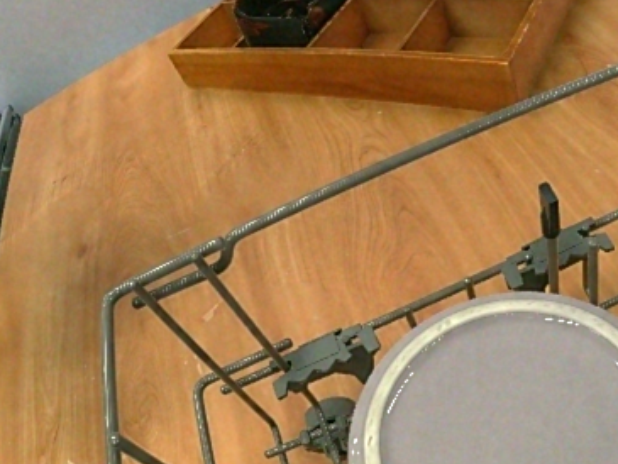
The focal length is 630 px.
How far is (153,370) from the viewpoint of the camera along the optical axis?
411mm

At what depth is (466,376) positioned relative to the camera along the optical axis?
0.186 metres

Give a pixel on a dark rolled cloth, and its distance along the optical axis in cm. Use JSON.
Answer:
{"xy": [280, 12], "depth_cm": 55.7}

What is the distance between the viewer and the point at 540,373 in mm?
178

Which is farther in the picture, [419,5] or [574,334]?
[419,5]

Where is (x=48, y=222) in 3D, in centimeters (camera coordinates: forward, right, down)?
(58.3, -25.5, -1.2)

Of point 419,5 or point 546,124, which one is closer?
point 546,124

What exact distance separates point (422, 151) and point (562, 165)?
225 mm

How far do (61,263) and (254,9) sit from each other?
0.932 feet

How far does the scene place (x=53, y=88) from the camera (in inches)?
33.34

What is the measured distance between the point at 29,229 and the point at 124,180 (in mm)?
117

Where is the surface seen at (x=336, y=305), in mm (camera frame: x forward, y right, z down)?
(387, 17, 45)

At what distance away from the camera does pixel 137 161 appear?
583 millimetres

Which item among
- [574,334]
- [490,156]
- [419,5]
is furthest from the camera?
[419,5]

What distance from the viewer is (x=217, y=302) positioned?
42.7 centimetres

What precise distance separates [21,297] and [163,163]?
0.580 feet

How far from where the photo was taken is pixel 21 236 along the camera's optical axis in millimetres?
589

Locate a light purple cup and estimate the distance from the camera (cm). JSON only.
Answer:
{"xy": [556, 452], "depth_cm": 16.0}

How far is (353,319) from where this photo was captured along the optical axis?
37.6 cm
